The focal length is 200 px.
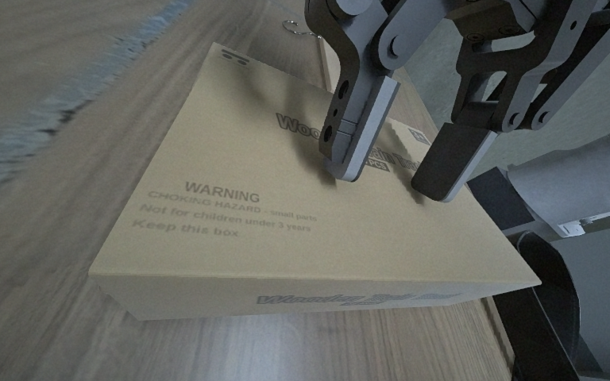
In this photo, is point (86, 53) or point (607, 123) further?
point (607, 123)

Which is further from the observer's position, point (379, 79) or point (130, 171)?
point (130, 171)

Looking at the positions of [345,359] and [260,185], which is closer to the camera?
[260,185]

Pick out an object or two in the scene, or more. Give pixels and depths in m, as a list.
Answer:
- brown cardboard package (204, 194): 0.059 m

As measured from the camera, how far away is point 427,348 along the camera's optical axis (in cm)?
14.7

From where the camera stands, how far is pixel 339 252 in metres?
0.066

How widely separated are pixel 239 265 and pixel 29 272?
11.0cm

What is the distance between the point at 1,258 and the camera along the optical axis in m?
0.085

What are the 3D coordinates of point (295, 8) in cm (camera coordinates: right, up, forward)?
(-2.2, 39.9, 43.1)

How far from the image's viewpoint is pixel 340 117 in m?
0.069

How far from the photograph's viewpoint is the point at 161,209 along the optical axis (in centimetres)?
5.1

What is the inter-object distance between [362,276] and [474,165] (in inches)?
3.05

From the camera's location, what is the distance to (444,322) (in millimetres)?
165

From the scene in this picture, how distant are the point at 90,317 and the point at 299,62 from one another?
1.132ft

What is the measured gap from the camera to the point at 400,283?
0.240ft

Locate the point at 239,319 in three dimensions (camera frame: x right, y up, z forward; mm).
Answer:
(-36, -71, 108)

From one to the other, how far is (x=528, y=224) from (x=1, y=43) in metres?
0.729

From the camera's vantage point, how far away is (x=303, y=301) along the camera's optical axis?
0.264 feet
